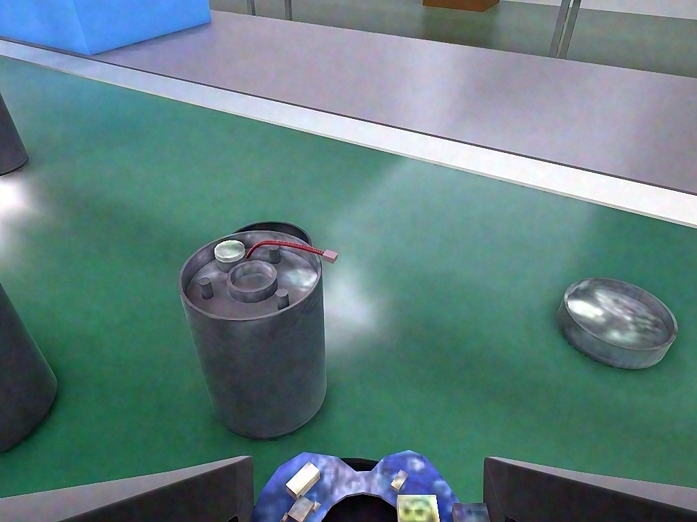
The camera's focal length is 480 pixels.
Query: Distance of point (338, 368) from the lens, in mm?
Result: about 260 millimeters
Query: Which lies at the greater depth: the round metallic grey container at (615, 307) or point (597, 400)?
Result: the round metallic grey container at (615, 307)
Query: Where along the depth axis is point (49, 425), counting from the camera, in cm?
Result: about 23.2 centimeters
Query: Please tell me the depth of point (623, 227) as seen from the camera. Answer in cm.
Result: about 36.9 centimeters
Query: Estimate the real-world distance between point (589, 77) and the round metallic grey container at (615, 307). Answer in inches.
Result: about 18.7 inches
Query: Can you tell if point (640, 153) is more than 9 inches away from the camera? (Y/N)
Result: Y
